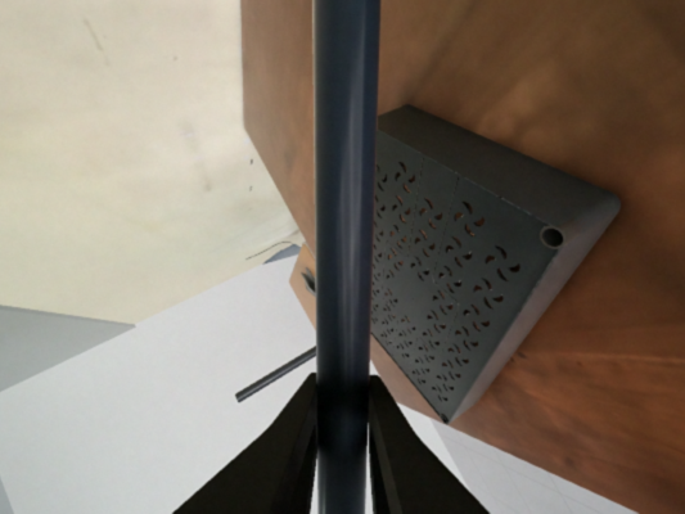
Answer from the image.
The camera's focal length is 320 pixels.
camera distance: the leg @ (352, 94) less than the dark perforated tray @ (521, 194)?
yes
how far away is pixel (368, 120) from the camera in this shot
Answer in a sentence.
Pixel (368, 120) sits about 7.5 centimetres away.
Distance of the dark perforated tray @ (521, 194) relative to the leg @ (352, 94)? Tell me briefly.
Looks like 20.3 centimetres.
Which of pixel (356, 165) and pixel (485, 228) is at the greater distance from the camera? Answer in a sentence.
That's pixel (485, 228).
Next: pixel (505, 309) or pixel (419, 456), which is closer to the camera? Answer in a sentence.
Pixel (419, 456) is closer.
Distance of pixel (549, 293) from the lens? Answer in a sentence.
Its depth is about 27.9 centimetres.
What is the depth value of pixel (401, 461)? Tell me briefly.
Around 6.0 centimetres.
